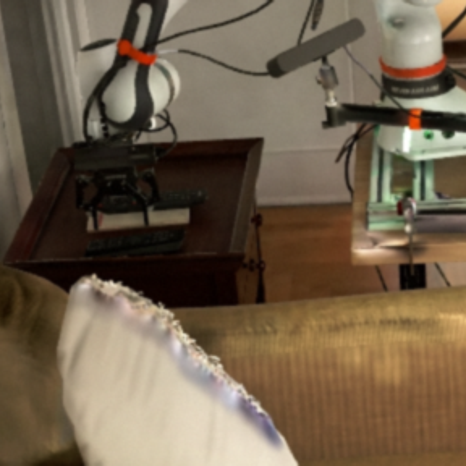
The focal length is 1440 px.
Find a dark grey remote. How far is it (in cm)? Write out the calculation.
Location: (152, 241)
Endpoints: (86, 250), (184, 238)
Apparent size = √((184 - 86)² + (250 - 238)²) = 99 px
Actual size ≈ 17.7 cm
Distance from the camera = focal length × actual size / apparent size = 1440 × 17.7 / 99 = 257.5 cm
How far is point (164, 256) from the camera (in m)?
2.490
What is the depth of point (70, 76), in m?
3.876
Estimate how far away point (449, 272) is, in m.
3.794
